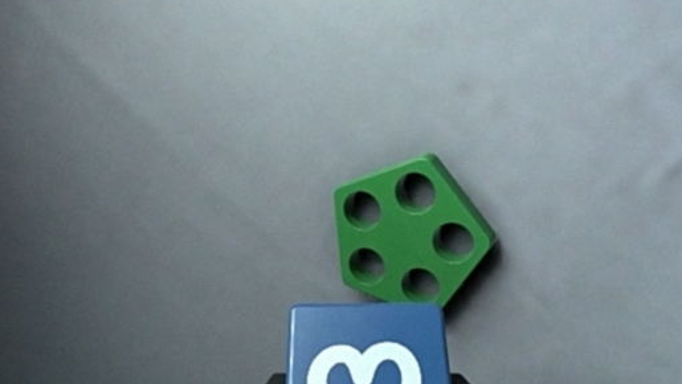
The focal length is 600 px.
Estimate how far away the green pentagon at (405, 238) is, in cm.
18.8
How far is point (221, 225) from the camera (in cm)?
23.0
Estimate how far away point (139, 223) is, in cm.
24.7
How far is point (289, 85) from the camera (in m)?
0.20
